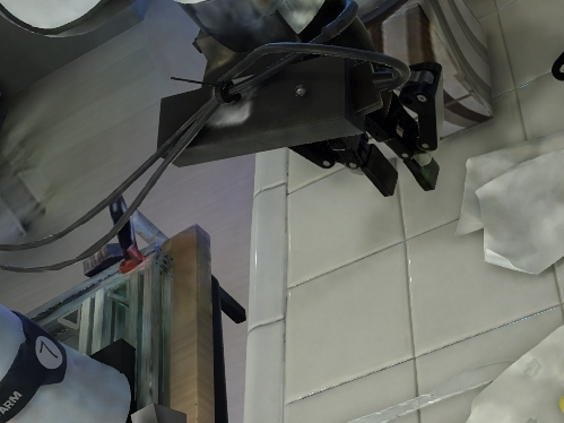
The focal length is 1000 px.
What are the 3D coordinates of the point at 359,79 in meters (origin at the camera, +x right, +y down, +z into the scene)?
(0.041, -0.068, 0.516)

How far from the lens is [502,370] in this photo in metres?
0.650

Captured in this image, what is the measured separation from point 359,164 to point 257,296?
19.5cm

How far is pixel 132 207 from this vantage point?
598 mm

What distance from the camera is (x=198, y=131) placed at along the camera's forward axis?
56.2 centimetres

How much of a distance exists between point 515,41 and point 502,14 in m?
0.045

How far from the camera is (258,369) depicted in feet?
2.576

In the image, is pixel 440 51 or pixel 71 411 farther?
pixel 71 411

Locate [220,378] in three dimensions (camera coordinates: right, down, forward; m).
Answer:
(-0.072, 0.198, 1.188)

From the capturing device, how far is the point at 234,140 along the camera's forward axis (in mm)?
555

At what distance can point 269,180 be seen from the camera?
3.046 feet

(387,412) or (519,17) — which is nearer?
(387,412)

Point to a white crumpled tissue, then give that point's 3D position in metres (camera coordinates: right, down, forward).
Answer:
(541,224), at (0.183, 0.009, 0.697)

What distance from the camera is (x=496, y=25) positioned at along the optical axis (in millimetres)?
874

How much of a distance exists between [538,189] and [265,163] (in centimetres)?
31.1

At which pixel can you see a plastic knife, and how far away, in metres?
(451, 389), 0.665 metres

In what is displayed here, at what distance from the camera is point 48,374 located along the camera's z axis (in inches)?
38.49

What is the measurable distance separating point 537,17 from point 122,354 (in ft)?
1.870

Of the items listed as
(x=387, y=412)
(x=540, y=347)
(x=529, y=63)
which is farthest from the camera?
(x=529, y=63)
